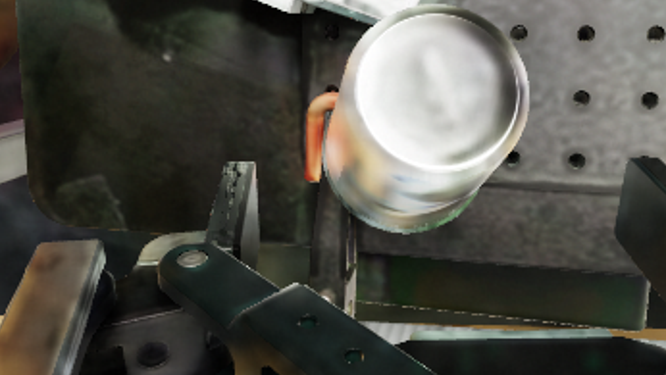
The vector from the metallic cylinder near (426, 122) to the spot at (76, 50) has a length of 211 mm.
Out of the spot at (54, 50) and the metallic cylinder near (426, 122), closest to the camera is the metallic cylinder near (426, 122).
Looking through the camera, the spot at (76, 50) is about 326 mm away.
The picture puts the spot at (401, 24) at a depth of 189 mm.
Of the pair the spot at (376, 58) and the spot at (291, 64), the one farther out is the spot at (291, 64).
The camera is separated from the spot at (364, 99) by 186 mm.
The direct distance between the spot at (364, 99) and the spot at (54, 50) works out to 206 mm.
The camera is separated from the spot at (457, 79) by 187 mm.
